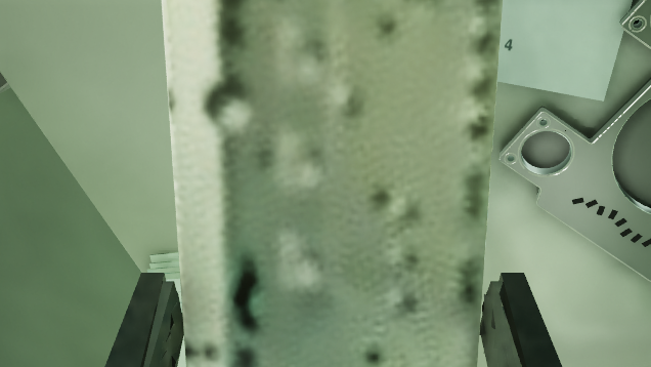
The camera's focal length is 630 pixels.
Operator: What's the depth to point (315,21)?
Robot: about 11.1 cm
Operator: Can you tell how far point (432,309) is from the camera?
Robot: about 12.2 cm
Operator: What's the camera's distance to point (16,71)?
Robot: about 41.6 cm
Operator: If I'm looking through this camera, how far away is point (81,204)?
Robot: about 140.7 cm
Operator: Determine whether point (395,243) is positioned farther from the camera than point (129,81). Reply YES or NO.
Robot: NO
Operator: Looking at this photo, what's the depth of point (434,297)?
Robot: about 12.2 cm
